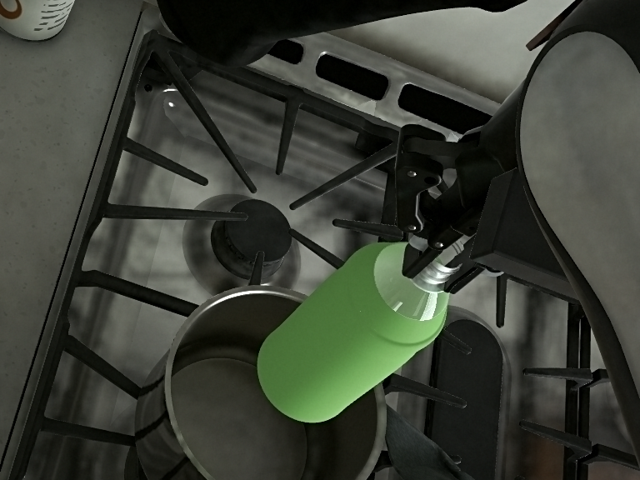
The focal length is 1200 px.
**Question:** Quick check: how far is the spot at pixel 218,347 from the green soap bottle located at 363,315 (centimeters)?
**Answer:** 29.3 cm

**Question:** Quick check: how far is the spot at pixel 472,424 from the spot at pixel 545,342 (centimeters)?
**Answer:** 16.1 cm

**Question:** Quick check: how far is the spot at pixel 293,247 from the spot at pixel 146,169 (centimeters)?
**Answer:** 15.7 cm

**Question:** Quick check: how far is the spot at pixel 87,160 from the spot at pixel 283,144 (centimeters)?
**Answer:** 17.7 cm

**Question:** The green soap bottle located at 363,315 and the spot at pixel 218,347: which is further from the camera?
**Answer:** The spot at pixel 218,347

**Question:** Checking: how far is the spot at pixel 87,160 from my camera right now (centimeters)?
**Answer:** 105.2 cm

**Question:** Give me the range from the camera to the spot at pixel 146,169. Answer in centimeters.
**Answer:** 110.2 cm

